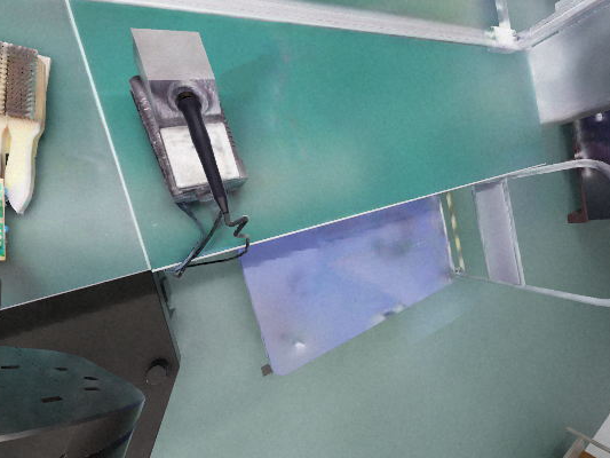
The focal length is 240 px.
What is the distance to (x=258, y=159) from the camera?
0.439 metres

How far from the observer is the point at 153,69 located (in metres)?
0.247

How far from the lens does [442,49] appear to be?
0.629 m

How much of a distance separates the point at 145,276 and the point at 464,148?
0.996 metres

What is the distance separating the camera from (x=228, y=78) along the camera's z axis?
0.423 metres

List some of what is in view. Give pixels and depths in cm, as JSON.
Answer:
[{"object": "soldering iron cord", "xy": [232, 223], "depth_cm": 23.7}, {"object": "soldering station", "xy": [137, 96], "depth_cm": 29.7}]

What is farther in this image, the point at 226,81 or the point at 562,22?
the point at 562,22

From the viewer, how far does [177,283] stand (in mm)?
1051

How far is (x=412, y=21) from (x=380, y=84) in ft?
0.690

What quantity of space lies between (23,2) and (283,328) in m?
1.014

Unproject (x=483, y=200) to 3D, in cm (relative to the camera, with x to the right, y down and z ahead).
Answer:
(87.2, -13.8, 113.5)

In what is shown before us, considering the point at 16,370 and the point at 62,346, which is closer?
the point at 16,370

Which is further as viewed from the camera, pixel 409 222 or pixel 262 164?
pixel 409 222

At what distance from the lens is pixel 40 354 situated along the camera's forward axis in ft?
0.412

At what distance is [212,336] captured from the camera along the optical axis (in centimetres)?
109.6

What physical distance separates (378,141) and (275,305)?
74.1 centimetres

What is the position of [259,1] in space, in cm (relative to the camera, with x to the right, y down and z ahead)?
(-7.9, -40.7, 44.0)

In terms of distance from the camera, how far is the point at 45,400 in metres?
0.084
